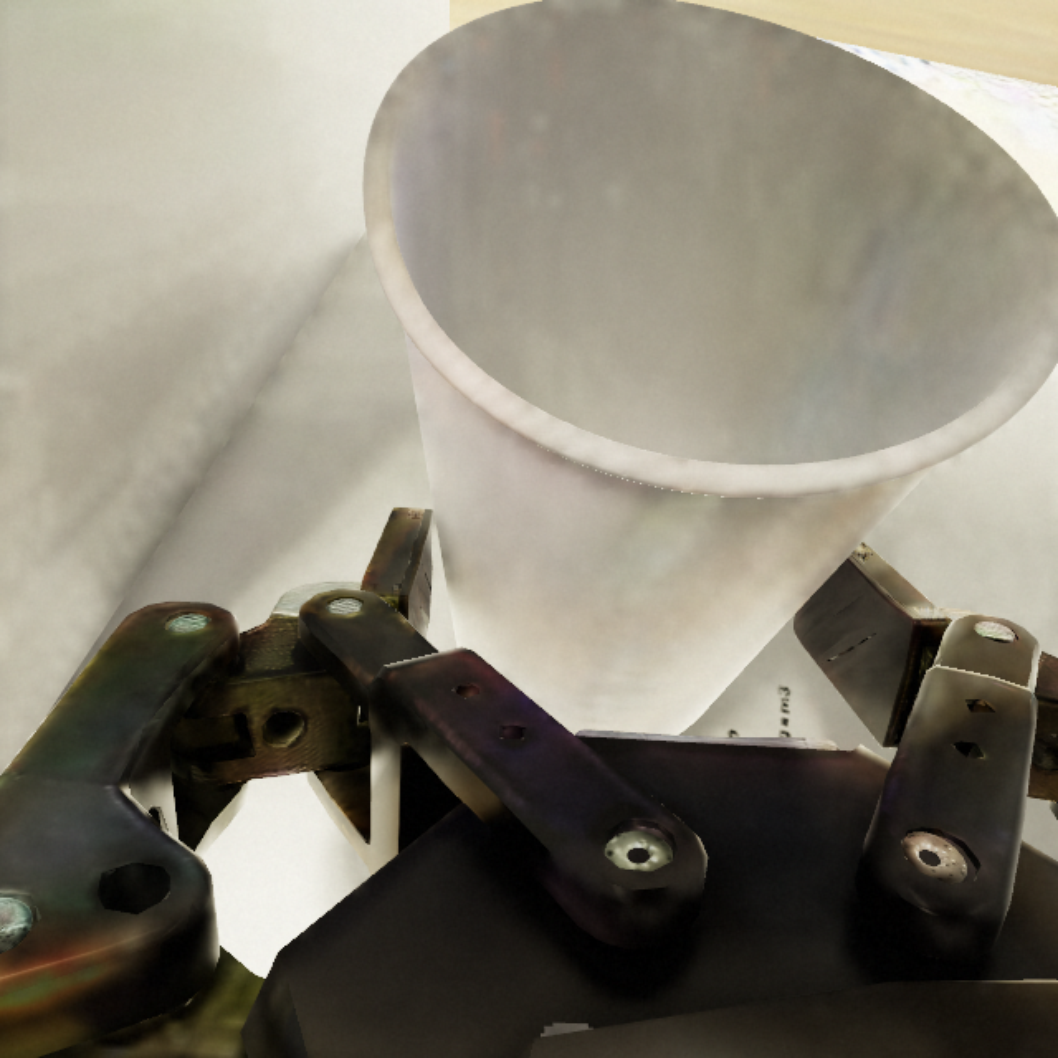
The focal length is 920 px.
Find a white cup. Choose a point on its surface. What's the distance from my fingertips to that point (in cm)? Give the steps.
Where the fingertips would meet: at (614, 549), depth ~ 17.5 cm
White cup: at (685, 184), depth ~ 15.4 cm
Ahead = object depth - fingertip depth = 15.4 - 17.5 = -2.1 cm
Right of the fingertips ~ 1.0 cm
Down from the fingertips ~ -6.1 cm
Distance = sqrt(ahead**2 + right**2 + down**2) = sqrt((-2.1)**2 + 1.0**2 + (-6.1)**2) = 6.5 cm
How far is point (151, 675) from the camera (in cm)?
10.1
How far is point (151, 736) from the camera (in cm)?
9.3
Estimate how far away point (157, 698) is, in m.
0.10
